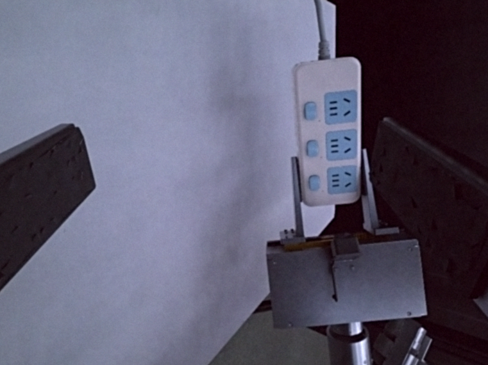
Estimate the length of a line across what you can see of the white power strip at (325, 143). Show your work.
Real size: about 18.1 cm
Edge pixels: (325, 39), (325, 205)
Size in the image = 205 - 39 = 166 px
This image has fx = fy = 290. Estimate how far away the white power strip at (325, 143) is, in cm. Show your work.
Depth = focal length * real size / size in the image = 290 * 18.1 / 166 = 31.6 cm
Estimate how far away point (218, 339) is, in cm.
38.6
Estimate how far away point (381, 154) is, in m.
0.09
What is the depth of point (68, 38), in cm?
20.5
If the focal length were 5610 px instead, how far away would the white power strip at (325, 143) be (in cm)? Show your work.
Depth = focal length * real size / size in the image = 5610 * 18.1 / 166 = 611.7 cm
